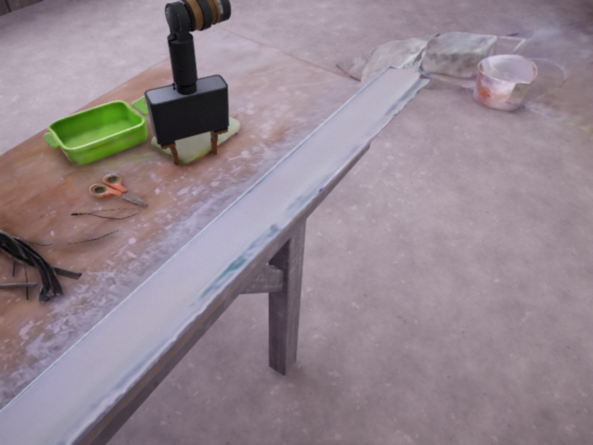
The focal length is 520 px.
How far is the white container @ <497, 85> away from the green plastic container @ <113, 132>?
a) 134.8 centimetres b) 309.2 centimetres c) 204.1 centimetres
c
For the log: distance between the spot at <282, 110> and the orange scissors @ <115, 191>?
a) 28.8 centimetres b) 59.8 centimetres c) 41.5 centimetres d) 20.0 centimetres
c
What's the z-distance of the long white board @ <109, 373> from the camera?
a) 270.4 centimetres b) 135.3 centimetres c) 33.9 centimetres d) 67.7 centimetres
d
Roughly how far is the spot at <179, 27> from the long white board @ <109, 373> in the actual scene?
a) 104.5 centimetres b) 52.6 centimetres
b
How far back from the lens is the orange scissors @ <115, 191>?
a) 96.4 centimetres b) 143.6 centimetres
a
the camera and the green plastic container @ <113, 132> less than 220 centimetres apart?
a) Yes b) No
a
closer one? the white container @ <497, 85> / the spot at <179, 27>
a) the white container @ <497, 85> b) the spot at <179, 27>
b
